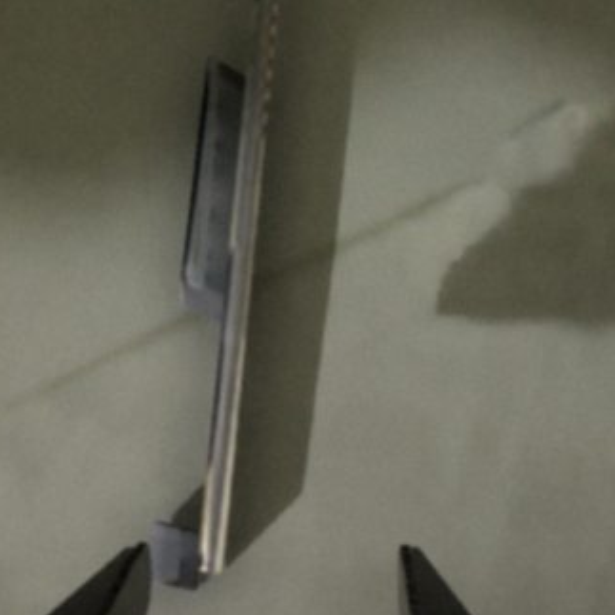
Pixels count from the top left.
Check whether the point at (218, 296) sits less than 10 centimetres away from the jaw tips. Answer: Yes.
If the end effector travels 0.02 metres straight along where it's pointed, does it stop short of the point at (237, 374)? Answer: Yes.
